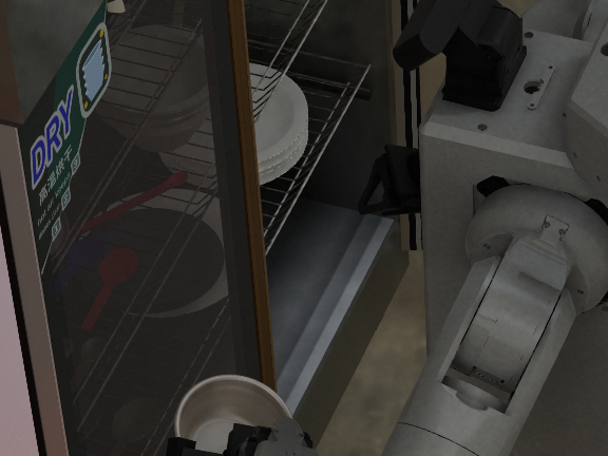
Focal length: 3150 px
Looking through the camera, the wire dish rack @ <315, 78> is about 4.68 meters away.
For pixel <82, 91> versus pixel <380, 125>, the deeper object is pixel <380, 125>.
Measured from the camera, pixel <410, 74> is 4.64 meters away.
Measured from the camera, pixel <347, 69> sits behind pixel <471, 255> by 1.44 meters.
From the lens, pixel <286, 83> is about 4.57 meters away.
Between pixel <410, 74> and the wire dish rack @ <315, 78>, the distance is 0.15 meters.
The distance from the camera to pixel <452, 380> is 3.11 meters.
